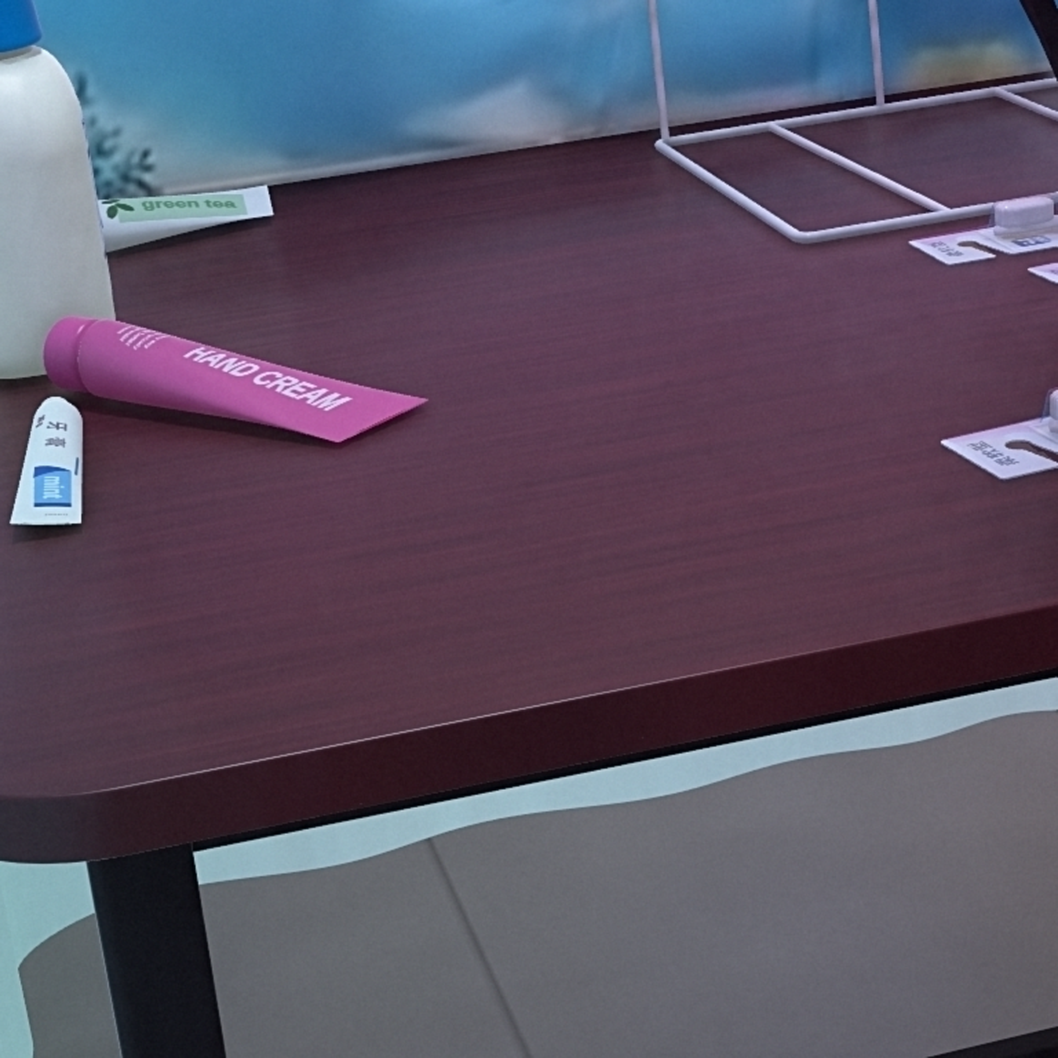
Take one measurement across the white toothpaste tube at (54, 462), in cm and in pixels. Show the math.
Actual size: about 1.9 cm
Edges: (25, 461), (82, 463)
Size in the image = sqrt((82 - 25)^2 + (463 - 461)^2) = 57 px
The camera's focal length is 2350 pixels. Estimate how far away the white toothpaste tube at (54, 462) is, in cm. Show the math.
Distance = focal length * actual size / size in the image = 2350 * 1.9 / 57 = 78.3 cm
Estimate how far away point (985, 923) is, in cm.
185.6
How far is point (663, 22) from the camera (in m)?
1.207
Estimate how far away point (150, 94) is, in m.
1.161
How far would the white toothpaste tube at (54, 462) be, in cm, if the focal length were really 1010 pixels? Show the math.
Distance = focal length * actual size / size in the image = 1010 * 1.9 / 57 = 33.7 cm
